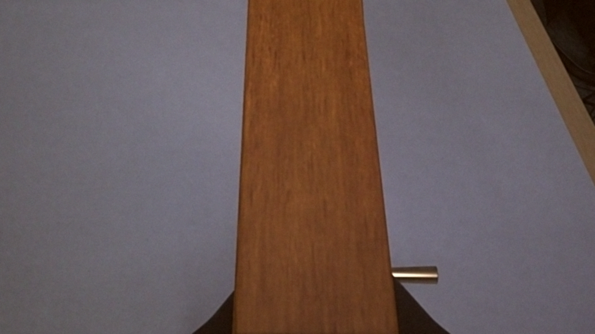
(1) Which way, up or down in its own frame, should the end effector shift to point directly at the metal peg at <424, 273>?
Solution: down
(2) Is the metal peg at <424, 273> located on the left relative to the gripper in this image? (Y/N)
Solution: N
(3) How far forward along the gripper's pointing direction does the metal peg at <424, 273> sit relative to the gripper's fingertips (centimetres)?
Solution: 7.4 cm
